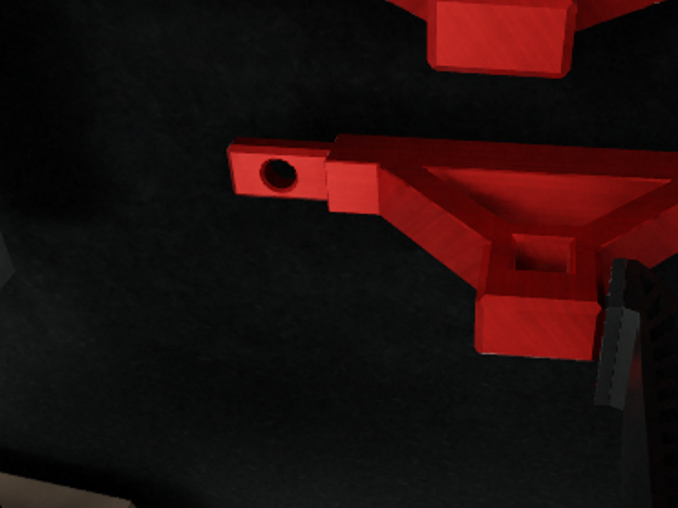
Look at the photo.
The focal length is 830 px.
depth order the spot at pixel [194, 419] vs the spot at pixel [371, 55] - farther ... The spot at pixel [194, 419].
camera depth of the spot at pixel [381, 50] ... 14.8 cm.
closest between the spot at pixel [547, 276] and the spot at pixel [426, 302] ... The spot at pixel [547, 276].
the spot at pixel [117, 412] depth ... 22.0 cm.
